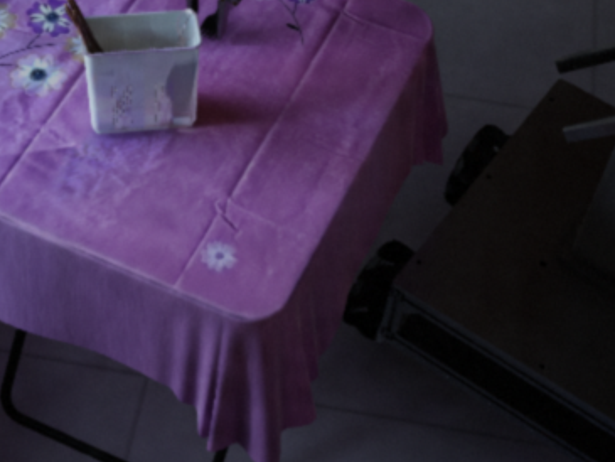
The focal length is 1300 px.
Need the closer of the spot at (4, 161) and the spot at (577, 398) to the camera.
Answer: The spot at (4, 161)
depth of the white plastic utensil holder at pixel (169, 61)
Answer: 1.64 m
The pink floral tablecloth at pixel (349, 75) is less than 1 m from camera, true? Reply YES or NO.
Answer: NO
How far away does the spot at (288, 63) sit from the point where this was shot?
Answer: 1.84 m
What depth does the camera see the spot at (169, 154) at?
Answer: 1.73 m
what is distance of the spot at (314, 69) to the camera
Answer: 1.84 m
